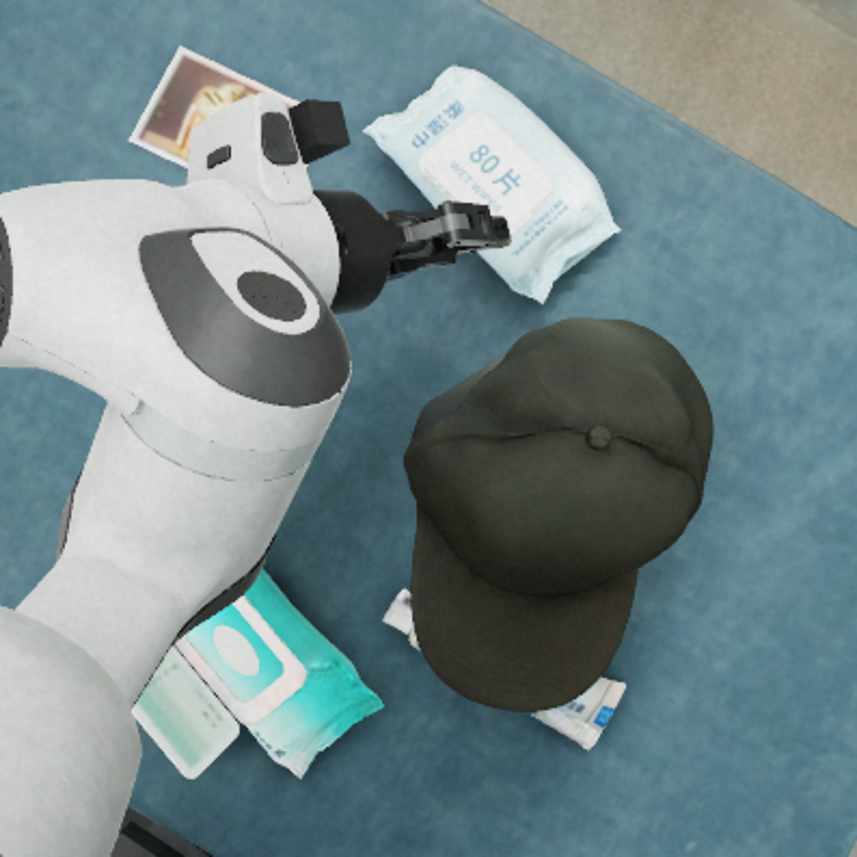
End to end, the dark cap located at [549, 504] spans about 26 cm.
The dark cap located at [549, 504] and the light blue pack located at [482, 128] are 39 cm apart.
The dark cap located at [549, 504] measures 15 cm across.
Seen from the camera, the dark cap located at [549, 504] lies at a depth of 57 cm.
